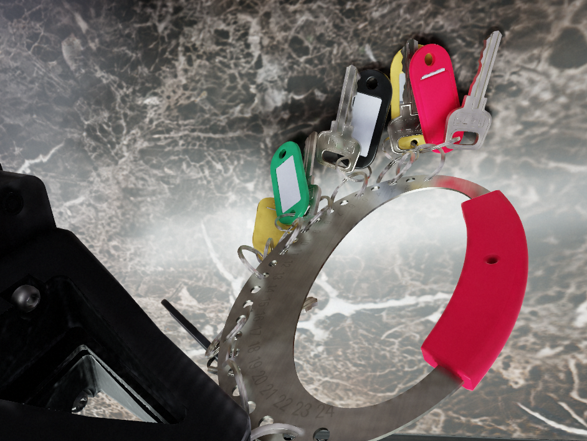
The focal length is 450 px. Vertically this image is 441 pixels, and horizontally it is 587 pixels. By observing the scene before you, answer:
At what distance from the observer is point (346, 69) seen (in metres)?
0.22

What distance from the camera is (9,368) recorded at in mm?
107

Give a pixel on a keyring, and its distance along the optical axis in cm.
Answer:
(488, 249), 13.5 cm

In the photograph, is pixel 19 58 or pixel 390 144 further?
pixel 19 58

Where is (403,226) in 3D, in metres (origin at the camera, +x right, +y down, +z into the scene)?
(0.061, 0.003, 0.248)

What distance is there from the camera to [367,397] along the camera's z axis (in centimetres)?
31.3

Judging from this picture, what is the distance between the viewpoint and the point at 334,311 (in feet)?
0.94

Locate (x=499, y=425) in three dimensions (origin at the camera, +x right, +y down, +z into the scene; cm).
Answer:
(13.6, 13.6, 29.8)

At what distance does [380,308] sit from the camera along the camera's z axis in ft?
0.91

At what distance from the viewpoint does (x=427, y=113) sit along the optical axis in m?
0.20

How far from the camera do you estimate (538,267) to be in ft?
0.79

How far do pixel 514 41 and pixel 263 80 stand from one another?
11.6 centimetres

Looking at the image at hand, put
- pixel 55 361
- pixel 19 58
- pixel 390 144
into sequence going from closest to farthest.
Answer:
pixel 55 361
pixel 390 144
pixel 19 58

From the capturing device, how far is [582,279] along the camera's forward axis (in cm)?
24.0

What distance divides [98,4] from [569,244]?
0.890 feet

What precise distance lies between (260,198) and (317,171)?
3.8 centimetres

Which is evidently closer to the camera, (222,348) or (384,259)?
(222,348)
